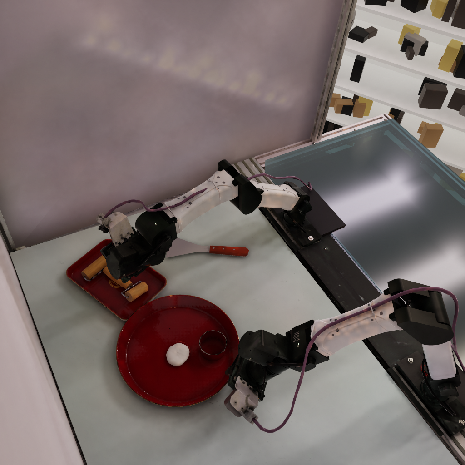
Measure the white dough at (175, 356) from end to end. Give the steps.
True size ≈ 6.0 cm
Opposite edges: (172, 365), (182, 343)
Size in pixels = √((182 − 172)² + (365 − 343)²) = 24 px
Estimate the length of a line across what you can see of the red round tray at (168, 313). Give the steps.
True size ≈ 29.4 cm
Opposite edges: (156, 404), (196, 296)
Size in pixels = √((196 − 156)² + (404 − 296)²) = 115 px
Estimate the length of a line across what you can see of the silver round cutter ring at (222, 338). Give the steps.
True size ≈ 7.5 cm
Opposite edges: (213, 330), (213, 361)
Size in pixels = 361 − 330 = 31 px
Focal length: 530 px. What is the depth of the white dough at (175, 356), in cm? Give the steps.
Distance = focal length × true size ÷ size in pixels = 530 × 6.0 ÷ 24 = 132.5 cm
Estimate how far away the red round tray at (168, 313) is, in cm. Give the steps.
Distance = focal length × true size ÷ size in pixels = 530 × 29.4 ÷ 115 = 135.5 cm
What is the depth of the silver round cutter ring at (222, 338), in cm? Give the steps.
Distance = focal length × true size ÷ size in pixels = 530 × 7.5 ÷ 31 = 128.2 cm
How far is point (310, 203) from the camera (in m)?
1.639
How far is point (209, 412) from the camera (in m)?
1.219
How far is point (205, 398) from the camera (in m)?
1.206
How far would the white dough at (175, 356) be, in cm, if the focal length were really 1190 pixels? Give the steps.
Distance = focal length × true size ÷ size in pixels = 1190 × 6.0 ÷ 24 = 297.5 cm
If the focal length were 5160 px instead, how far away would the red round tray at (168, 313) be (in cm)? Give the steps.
Distance = focal length × true size ÷ size in pixels = 5160 × 29.4 ÷ 115 = 1319.2 cm
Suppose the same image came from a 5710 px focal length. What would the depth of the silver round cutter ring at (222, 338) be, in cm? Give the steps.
Distance = focal length × true size ÷ size in pixels = 5710 × 7.5 ÷ 31 = 1381.5 cm
